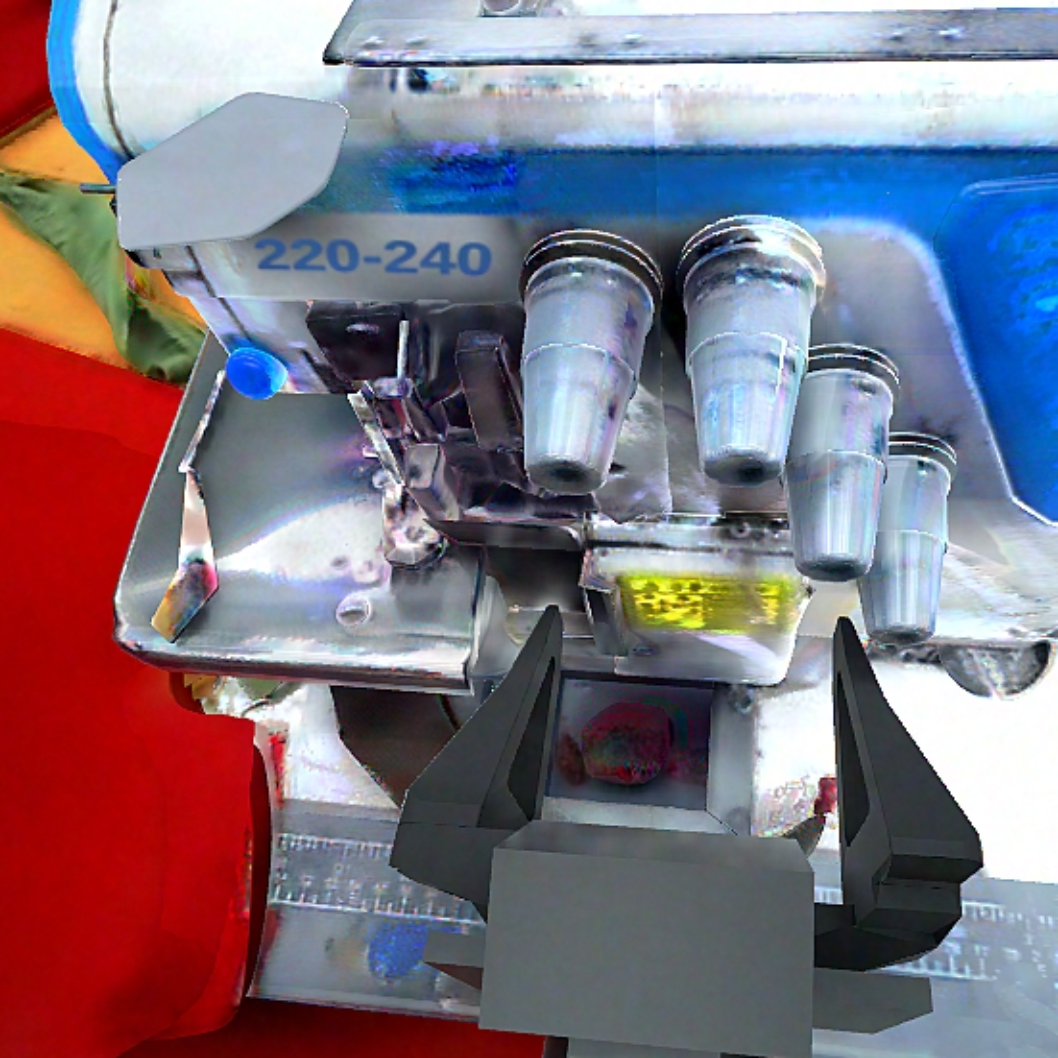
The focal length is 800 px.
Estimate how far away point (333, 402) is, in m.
0.272
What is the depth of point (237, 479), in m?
0.262
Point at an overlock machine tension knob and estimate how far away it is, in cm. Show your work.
Pixel: (755, 392)
Opposite edges: (749, 241), (749, 487)
Size in pixels = 487 - 241 = 246 px
Real size ≈ 4.4 cm
Distance from the camera = focal length * real size / size in pixels = 800 * 4.4 / 246 = 14.3 cm
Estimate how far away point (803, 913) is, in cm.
10.1
